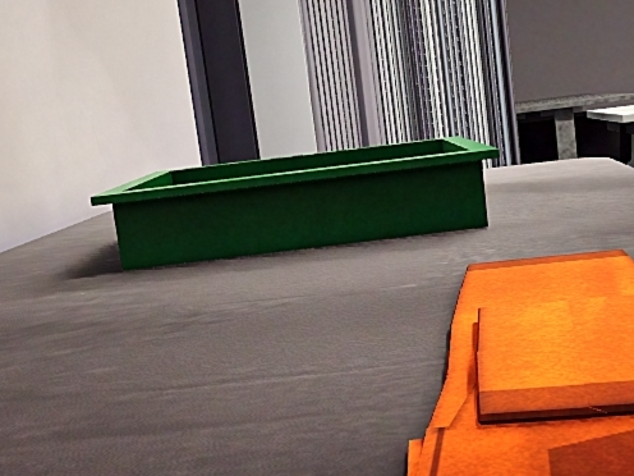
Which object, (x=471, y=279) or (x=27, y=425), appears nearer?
(x=27, y=425)

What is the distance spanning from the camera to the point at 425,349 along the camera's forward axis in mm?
450

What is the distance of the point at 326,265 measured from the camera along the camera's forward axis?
723 millimetres

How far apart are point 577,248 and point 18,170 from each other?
76.5 centimetres

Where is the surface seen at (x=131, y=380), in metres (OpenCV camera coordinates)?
(-0.096, 0.074, 0.470)

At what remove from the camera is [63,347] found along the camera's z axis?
56.4 cm

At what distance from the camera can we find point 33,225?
3.876 ft

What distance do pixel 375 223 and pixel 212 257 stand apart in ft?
0.490

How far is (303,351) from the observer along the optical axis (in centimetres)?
48.0

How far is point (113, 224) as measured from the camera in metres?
1.215

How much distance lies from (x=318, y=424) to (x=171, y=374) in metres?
0.129

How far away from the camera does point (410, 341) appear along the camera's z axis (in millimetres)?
470

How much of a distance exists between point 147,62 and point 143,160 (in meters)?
0.212

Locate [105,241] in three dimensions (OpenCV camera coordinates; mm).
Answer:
(-244, 4, 1055)

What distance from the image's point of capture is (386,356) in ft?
1.473

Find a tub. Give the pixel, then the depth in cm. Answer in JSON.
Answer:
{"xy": [352, 197], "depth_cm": 80.1}

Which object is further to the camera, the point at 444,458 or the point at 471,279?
the point at 471,279
